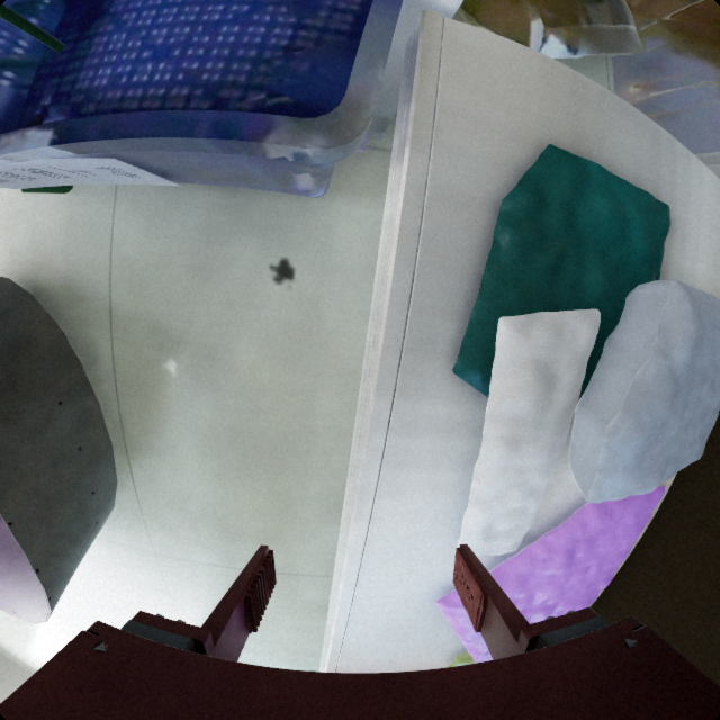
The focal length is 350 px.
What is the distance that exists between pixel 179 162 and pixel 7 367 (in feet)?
1.07

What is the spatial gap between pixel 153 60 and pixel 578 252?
1.886 feet

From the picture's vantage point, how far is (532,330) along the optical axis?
6.41 inches

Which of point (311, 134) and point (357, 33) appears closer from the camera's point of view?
point (311, 134)

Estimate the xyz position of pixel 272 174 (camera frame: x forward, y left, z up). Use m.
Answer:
(0.274, 0.078, 0.165)

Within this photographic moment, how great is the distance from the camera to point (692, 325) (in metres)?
0.13

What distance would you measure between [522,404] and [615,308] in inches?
4.20

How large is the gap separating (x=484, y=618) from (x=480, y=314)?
0.15 meters

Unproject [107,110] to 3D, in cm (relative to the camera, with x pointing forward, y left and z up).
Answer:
(31.5, 36.5, 36.0)

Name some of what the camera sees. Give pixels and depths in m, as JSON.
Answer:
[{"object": "blue-grey crumpled parcel", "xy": [662, 376], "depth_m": 0.136}, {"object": "white flat packet", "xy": [537, 396], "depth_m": 0.172}]

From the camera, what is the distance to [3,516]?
198 mm

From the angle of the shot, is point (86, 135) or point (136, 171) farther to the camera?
point (136, 171)

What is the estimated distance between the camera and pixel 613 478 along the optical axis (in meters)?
0.15

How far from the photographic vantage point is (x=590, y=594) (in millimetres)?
284

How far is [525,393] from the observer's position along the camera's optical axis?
172mm

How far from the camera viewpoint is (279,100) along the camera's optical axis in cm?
35.2

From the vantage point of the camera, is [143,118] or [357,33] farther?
[357,33]

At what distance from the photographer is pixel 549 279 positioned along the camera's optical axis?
18.1 cm
